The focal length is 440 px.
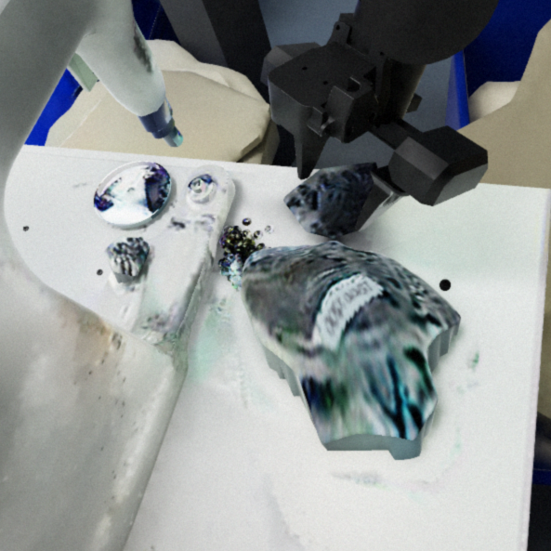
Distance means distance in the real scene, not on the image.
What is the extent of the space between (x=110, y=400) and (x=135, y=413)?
3.8 cm

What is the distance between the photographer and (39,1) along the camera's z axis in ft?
0.661

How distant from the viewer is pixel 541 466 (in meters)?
0.730

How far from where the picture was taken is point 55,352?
0.231 m

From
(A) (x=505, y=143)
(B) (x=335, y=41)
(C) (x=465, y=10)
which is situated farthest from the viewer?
(A) (x=505, y=143)

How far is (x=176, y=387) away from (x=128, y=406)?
0.059m

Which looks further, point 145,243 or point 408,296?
point 145,243

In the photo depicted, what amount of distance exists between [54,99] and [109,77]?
1483 mm

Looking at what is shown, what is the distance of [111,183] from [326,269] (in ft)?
0.952

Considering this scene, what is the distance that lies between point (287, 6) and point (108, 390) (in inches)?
71.89

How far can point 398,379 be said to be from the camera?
0.308m

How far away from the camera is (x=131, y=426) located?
0.317 meters

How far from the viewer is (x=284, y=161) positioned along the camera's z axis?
135.0 centimetres

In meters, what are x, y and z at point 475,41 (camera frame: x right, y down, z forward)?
(0.432, -0.509, 0.963)

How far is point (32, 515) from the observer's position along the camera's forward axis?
0.236 meters

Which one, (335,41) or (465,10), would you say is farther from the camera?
(335,41)

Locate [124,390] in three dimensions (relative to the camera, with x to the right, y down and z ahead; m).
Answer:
(-0.104, 0.079, 0.300)

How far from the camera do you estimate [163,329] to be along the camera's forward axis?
1.232 feet

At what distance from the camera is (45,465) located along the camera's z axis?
23.9 centimetres

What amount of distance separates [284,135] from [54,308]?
1.149m

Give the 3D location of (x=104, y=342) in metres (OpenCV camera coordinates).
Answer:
(-0.106, 0.041, 0.269)

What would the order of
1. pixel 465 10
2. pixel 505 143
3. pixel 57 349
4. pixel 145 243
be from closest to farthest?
1. pixel 465 10
2. pixel 57 349
3. pixel 145 243
4. pixel 505 143

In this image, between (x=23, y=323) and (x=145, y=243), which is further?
(x=145, y=243)
